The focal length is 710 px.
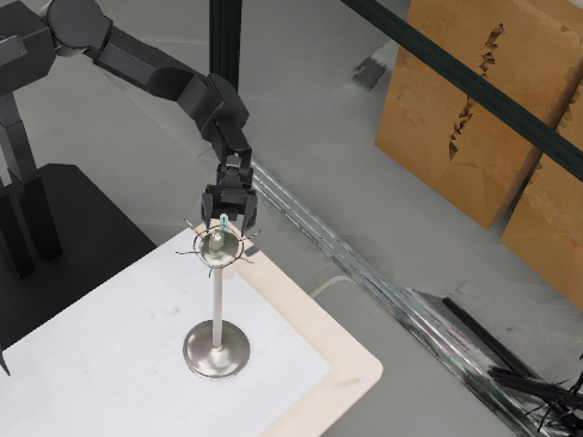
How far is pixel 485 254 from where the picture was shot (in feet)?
8.444

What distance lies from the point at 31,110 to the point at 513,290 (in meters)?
1.966

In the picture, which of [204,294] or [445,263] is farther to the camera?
[445,263]

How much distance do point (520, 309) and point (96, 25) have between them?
1.685 meters

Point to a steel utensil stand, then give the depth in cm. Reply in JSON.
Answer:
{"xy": [210, 348], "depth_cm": 156.3}

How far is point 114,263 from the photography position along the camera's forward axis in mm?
2142

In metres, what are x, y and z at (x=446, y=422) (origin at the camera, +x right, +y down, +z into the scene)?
(0.477, 0.627, 2.172)

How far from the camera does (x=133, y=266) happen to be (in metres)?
1.703

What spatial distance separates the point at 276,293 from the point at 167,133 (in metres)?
1.298

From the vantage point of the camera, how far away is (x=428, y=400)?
2.211 m

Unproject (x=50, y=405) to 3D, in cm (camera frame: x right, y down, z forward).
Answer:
(-50.2, 39.0, 147.3)

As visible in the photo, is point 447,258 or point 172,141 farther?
point 172,141

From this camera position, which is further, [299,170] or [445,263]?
[299,170]

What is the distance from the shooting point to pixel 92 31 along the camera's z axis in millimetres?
1511

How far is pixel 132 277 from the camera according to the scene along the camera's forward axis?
1.684 metres

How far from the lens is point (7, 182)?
260.2cm

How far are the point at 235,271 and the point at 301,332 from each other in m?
0.229

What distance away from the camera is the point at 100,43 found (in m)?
1.521
